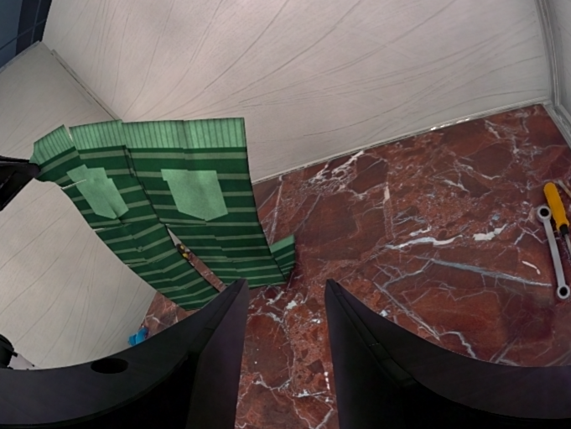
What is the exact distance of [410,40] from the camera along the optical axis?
41.2cm

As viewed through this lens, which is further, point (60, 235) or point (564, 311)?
point (60, 235)

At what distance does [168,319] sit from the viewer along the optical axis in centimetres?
67.5

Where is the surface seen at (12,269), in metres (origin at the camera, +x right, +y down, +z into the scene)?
(-0.796, 0.167, 0.496)

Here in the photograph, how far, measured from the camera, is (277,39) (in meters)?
0.49

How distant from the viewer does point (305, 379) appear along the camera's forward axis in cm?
35.8

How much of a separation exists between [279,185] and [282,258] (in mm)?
260

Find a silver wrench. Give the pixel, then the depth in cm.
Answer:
(563, 298), 18.9 cm

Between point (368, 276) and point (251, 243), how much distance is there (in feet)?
0.62

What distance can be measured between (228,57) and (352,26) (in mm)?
294

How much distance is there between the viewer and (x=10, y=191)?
0.770 ft

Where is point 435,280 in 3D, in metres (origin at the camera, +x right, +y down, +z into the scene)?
(0.210, 0.094, 0.334)

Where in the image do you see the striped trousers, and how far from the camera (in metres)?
(129, 157), 0.286 metres

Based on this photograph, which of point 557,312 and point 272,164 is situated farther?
point 272,164

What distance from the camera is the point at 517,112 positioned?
37.7 cm

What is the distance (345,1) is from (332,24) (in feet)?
0.19

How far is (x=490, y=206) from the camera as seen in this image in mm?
334

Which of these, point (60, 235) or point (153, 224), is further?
point (60, 235)

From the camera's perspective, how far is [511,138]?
1.190ft

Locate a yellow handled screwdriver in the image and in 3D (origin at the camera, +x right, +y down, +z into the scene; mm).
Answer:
[558,203], at (372, -11, 239)
